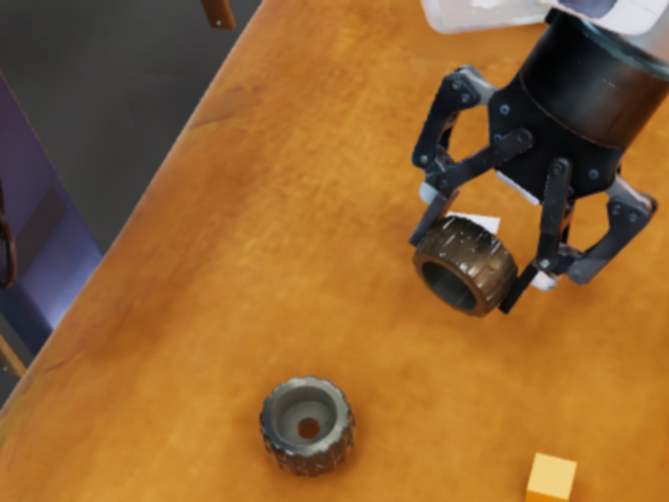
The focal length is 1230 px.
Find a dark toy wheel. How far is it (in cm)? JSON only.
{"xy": [473, 278], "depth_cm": 71.1}
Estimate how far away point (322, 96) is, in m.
0.925
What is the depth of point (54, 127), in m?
1.541
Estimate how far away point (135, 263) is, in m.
0.902
